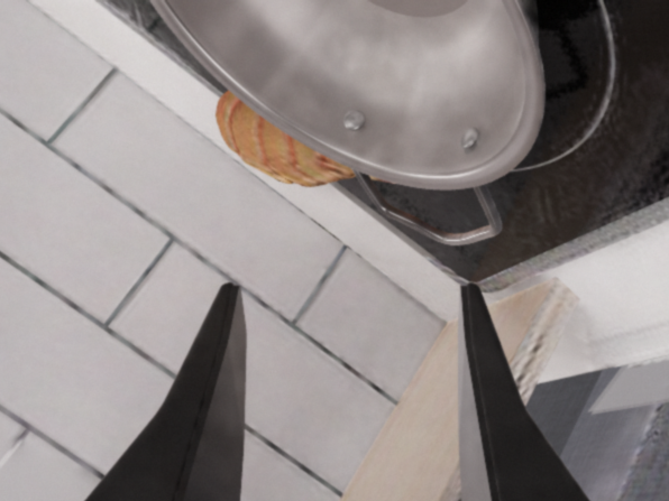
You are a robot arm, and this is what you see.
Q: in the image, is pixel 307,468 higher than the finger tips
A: No
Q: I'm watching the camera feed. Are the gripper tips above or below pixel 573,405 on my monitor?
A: Above
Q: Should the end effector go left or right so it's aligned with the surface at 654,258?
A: Right
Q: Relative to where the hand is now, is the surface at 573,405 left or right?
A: Right
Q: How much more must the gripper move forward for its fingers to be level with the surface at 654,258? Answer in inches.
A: 3.2 inches
